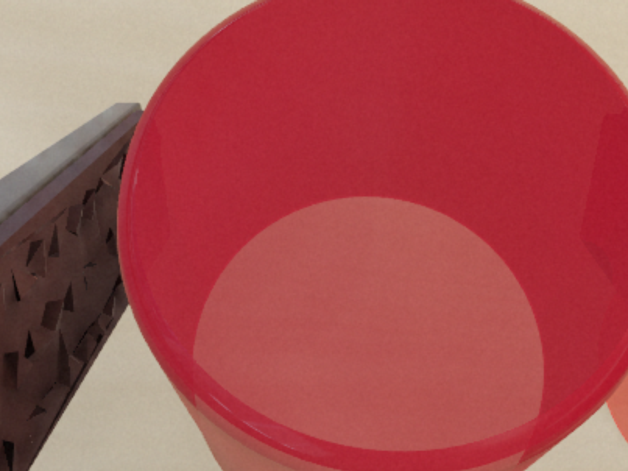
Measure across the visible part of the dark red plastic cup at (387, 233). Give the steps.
Real span ≈ 5.5 cm
Opposite edges: (183, 403), (600, 57)
Span in the image = √((600 − 183)² + (403 − 57)²) = 542 px
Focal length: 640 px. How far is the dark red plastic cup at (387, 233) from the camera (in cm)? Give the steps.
Depth = focal length × real span ÷ span in the image = 640 × 5.5 ÷ 542 = 6.5 cm
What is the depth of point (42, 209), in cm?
5.8
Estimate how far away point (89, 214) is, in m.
0.067
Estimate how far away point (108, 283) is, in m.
0.074
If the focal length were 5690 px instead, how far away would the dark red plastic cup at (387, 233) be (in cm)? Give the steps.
Depth = focal length × real span ÷ span in the image = 5690 × 5.5 ÷ 542 = 57.7 cm
